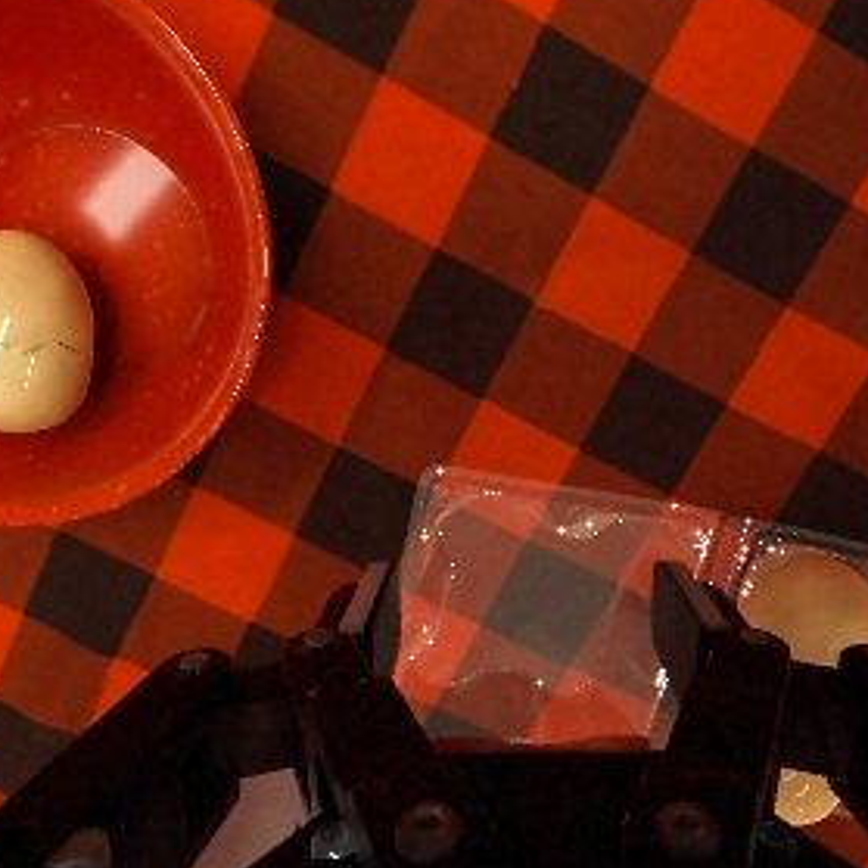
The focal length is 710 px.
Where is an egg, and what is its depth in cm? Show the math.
Pixel: (20, 315)
Edge pixels: (12, 231), (12, 348)
Apparent size = 348 - 231 = 117 px
Physical size: about 3.8 cm
Distance from the camera = focal length * physical size / apparent size = 710 * 3.8 / 117 = 23.1 cm
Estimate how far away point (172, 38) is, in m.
0.185
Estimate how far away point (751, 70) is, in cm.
24.0
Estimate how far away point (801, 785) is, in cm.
22.2
